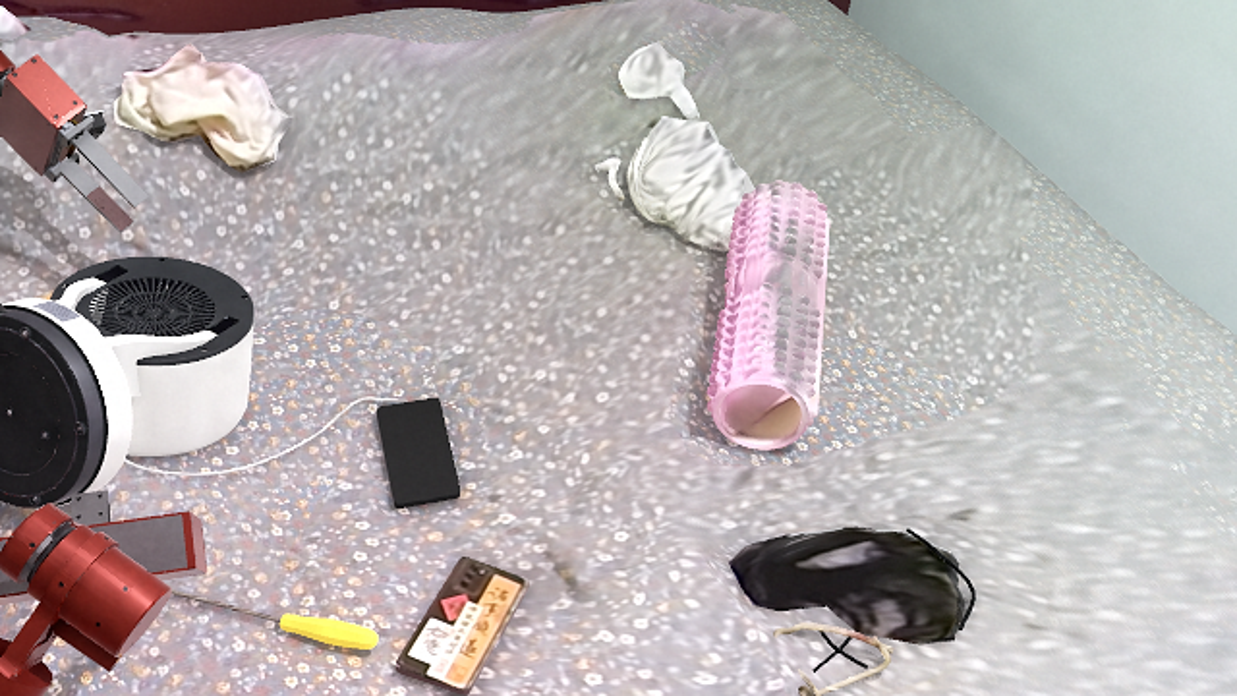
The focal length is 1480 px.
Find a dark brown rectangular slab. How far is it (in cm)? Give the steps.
Location: (453, 625)
Opposite edges: (429, 606), (496, 645)
Size in pixels = sqrt((496 - 429)^2 + (645 - 606)^2) = 78 px
Real size: about 7.6 cm
Depth = focal length * real size / size in pixels = 1480 * 7.6 / 78 = 144.2 cm
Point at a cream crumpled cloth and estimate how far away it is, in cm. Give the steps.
Location: (242, 93)
Opposite edges: (127, 73), (283, 134)
Size in pixels = sqrt((283 - 127)^2 + (134 - 73)^2) = 168 px
Real size: about 20.4 cm
Depth = focal length * real size / size in pixels = 1480 * 20.4 / 168 = 179.7 cm
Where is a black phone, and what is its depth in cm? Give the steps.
Location: (412, 430)
Opposite edges: (384, 459), (450, 446)
Size in pixels = sqrt((450 - 384)^2 + (459 - 446)^2) = 67 px
Real size: about 7.3 cm
Depth = focal length * real size / size in pixels = 1480 * 7.3 / 67 = 161.3 cm
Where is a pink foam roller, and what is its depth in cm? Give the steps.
Location: (762, 335)
Opposite edges: (719, 311), (823, 318)
Size in pixels = sqrt((823 - 719)^2 + (318 - 311)^2) = 104 px
Real size: about 12.4 cm
Depth = focal length * real size / size in pixels = 1480 * 12.4 / 104 = 176.5 cm
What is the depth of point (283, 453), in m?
1.55
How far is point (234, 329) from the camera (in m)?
1.51
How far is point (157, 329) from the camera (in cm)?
152.6
